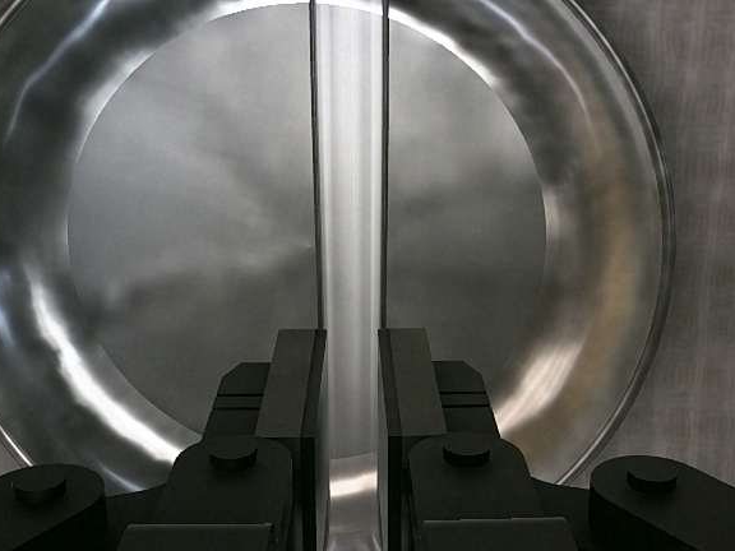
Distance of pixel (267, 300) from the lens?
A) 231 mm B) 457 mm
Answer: A) 231 mm
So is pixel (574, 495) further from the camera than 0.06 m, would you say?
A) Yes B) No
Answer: A) Yes
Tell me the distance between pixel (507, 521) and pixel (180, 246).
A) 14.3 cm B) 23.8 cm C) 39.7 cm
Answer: A) 14.3 cm
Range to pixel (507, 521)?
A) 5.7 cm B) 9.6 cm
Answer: B) 9.6 cm
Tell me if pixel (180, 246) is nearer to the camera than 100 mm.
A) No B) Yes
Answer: A) No
